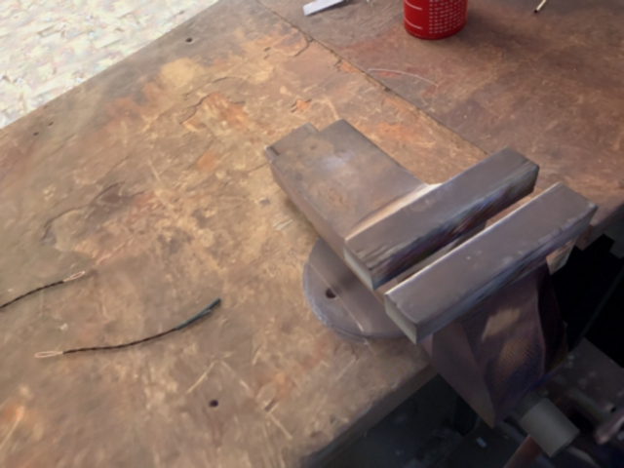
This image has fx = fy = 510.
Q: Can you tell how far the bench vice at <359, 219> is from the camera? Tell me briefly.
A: Around 12.2 in.
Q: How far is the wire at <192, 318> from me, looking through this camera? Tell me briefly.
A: Around 14.8 in.
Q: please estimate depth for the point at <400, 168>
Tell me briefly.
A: Roughly 12.9 in from the viewpoint.
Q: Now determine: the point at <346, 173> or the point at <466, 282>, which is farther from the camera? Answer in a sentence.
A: I think the point at <346, 173>.
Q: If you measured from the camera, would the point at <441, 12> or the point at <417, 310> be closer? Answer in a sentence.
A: That would be the point at <417, 310>.
